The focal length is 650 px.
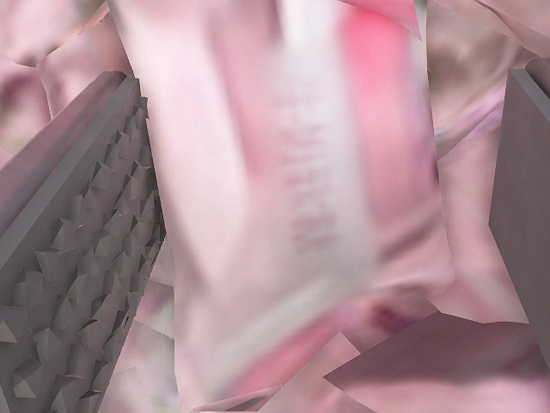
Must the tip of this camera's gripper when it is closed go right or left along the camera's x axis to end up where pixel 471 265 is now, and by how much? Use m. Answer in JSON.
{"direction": "right", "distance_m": 0.023}

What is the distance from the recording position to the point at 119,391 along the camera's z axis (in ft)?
0.295

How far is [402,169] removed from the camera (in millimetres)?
92

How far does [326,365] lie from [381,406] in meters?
0.015

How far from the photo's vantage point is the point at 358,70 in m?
0.087

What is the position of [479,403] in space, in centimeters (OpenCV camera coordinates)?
(2.4, 2.3, 7.4)

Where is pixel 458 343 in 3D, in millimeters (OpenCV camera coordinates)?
(26, 19, 90)

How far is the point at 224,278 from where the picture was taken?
9.0 cm

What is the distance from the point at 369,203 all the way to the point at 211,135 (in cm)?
2.4

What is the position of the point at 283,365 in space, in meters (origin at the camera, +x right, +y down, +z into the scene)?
(0.001, 0.023, 0.095)

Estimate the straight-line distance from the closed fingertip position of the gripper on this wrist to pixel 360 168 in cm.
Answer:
0.6

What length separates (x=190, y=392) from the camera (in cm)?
9.2

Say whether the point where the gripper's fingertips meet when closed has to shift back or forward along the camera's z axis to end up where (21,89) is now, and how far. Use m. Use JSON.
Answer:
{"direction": "forward", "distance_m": 0.018}

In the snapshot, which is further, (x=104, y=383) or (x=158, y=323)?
(x=158, y=323)

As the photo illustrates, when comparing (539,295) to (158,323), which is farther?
(158,323)

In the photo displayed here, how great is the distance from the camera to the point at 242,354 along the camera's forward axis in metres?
0.094

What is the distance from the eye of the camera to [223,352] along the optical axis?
0.093 m

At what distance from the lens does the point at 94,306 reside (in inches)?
2.68

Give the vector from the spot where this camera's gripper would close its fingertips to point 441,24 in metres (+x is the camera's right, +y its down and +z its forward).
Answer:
(0.018, -0.020, 0.006)

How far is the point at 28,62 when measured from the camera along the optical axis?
0.112 meters

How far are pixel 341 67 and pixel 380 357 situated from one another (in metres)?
0.039

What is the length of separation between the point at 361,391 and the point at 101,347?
0.032m

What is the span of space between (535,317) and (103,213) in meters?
0.051

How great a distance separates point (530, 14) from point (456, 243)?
0.116 ft

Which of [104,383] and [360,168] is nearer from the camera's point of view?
[104,383]
